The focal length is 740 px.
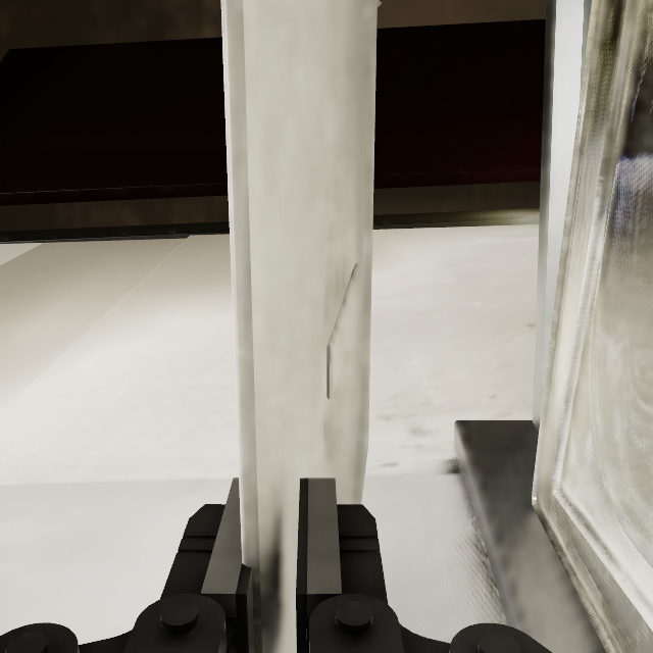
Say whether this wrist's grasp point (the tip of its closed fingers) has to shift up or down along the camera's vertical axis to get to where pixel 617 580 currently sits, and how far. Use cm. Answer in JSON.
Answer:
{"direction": "down", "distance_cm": 4.8}

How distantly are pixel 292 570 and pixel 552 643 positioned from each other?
8.73 inches

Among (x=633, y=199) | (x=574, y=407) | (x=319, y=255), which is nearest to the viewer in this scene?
(x=319, y=255)

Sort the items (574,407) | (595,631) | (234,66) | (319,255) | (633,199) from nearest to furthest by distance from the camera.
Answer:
1. (234,66)
2. (319,255)
3. (633,199)
4. (574,407)
5. (595,631)

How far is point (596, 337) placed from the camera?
0.291m

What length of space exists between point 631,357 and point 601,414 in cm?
3.1

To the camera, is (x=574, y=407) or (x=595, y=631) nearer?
(x=574, y=407)

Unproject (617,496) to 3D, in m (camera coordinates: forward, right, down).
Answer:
(0.259, 0.102, 0.059)

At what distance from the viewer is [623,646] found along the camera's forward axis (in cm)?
30.9

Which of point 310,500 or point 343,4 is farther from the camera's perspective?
point 343,4

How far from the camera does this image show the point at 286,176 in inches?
5.58

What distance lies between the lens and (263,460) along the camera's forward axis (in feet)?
0.360

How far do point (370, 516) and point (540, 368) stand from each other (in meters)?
0.439

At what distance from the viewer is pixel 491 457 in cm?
51.9

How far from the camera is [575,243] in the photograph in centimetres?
38.7

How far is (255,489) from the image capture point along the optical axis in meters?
0.108

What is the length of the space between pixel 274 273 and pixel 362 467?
0.297 meters

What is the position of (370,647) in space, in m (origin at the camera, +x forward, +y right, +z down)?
(0.095, 0.006, 0.041)

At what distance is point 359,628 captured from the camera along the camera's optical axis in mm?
96

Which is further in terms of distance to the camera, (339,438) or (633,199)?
(339,438)

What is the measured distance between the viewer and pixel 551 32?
482 millimetres

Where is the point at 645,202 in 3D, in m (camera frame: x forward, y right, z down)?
(0.257, 0.111, -0.043)

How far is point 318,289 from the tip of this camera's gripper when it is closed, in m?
0.080

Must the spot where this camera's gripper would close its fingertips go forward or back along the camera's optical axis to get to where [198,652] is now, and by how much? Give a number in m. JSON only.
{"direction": "back", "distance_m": 0.044}

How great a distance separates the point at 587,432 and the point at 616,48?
0.178 metres

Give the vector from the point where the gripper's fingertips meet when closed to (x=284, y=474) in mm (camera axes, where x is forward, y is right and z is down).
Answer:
(14, -1, -10)

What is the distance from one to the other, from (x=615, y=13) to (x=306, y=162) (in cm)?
25.0
